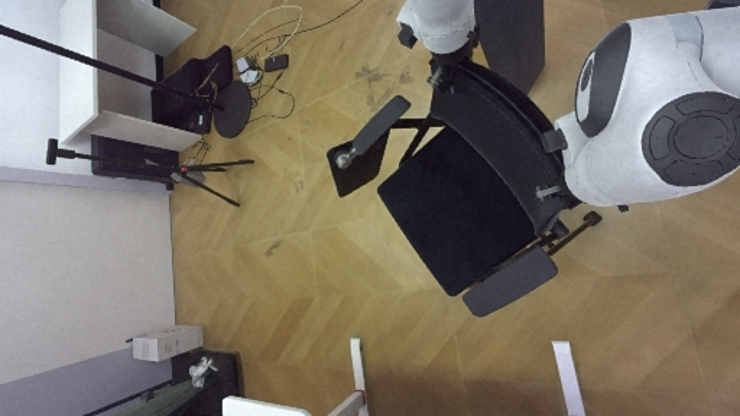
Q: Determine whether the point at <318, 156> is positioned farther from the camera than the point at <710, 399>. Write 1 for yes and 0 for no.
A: 1
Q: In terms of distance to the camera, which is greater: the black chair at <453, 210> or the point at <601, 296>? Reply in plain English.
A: The point at <601, 296> lies farther out.
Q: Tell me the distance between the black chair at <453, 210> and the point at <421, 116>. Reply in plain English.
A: It's about 75 cm.
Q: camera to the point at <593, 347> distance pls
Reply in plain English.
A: Close to 114 cm.
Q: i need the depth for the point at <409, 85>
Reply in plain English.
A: I'd estimate 158 cm.
